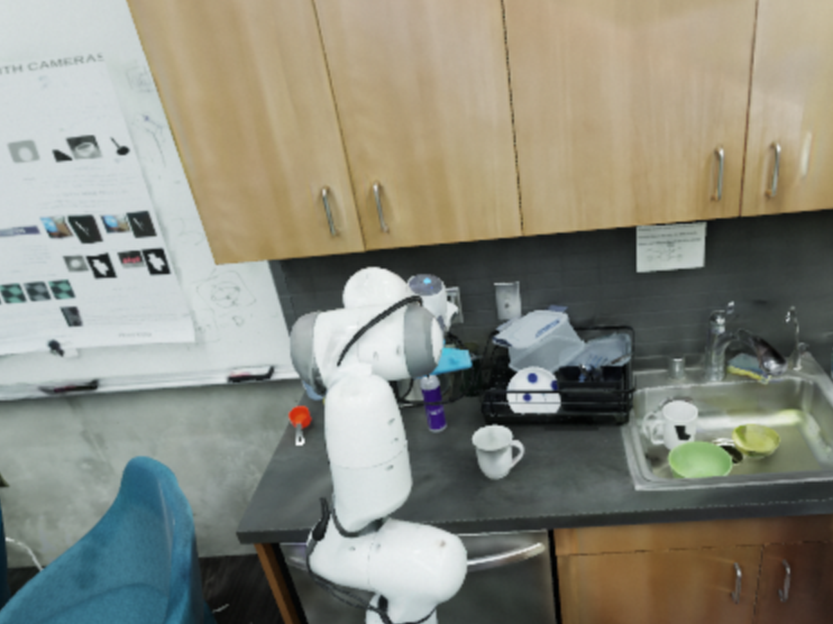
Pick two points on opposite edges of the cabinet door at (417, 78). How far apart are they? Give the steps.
Real size ≈ 34.1 cm
Edge pixels: (332, 86), (508, 70)
Size in pixels = sqrt((508 - 332)^2 + (86 - 70)^2) = 177 px
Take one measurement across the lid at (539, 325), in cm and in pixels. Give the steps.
Real size ≈ 20.4 cm
Edge pixels: (492, 341), (568, 317)
Size in pixels = sqrt((568 - 492)^2 + (341 - 317)^2) = 80 px
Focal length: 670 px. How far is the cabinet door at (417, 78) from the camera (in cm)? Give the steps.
Depth = focal length * real size / size in pixels = 670 * 34.1 / 177 = 129.1 cm
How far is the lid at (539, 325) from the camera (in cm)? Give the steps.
Depth = focal length * real size / size in pixels = 670 * 20.4 / 80 = 170.8 cm
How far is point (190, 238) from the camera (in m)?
1.944
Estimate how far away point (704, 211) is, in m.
1.409
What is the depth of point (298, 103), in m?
1.318
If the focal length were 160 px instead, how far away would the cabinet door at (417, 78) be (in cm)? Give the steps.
Depth = focal length * real size / size in pixels = 160 * 34.1 / 177 = 30.8 cm
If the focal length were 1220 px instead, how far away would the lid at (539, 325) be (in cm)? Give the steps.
Depth = focal length * real size / size in pixels = 1220 * 20.4 / 80 = 311.1 cm
